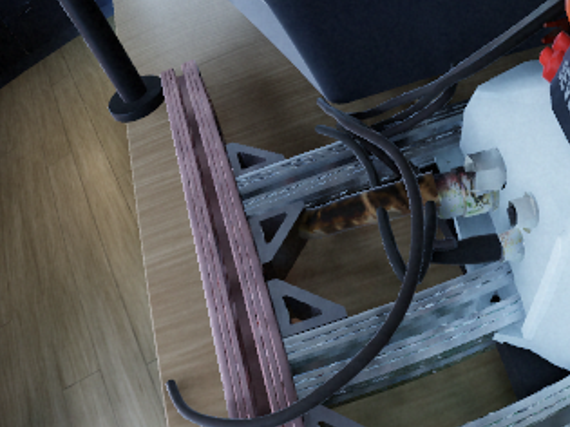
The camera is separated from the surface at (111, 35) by 0.38 metres.
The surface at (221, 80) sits 0.47 metres from the camera.
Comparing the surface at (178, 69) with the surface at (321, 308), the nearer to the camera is the surface at (321, 308).
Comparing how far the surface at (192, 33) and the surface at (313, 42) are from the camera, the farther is the surface at (192, 33).
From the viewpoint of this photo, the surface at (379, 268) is 0.30 metres away.
